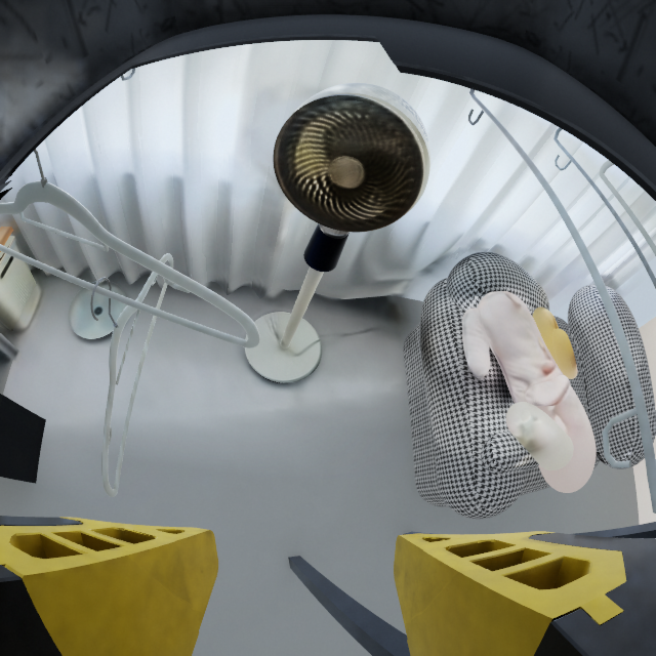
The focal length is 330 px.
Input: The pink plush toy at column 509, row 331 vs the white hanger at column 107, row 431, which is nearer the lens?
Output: the white hanger
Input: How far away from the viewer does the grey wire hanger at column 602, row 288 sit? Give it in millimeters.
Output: 133 millimeters
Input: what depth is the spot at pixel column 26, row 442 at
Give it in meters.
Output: 0.758 meters
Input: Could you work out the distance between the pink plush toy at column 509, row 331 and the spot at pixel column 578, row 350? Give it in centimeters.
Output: 62.3 centimeters
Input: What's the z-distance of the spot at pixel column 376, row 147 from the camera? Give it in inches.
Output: 17.5 inches
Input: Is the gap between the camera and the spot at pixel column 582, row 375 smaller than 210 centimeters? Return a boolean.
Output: true
